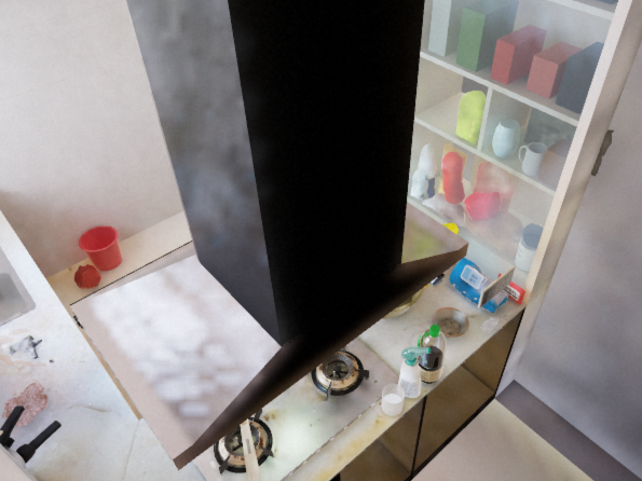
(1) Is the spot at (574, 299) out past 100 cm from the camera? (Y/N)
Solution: Y
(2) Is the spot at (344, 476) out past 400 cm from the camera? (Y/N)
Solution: N
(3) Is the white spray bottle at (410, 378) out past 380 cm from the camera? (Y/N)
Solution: N
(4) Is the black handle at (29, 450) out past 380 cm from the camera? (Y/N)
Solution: N
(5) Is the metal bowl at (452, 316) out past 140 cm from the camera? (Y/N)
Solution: Y
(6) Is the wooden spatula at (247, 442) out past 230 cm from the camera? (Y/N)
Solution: N
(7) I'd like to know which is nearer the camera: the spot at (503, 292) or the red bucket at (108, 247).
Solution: the spot at (503, 292)
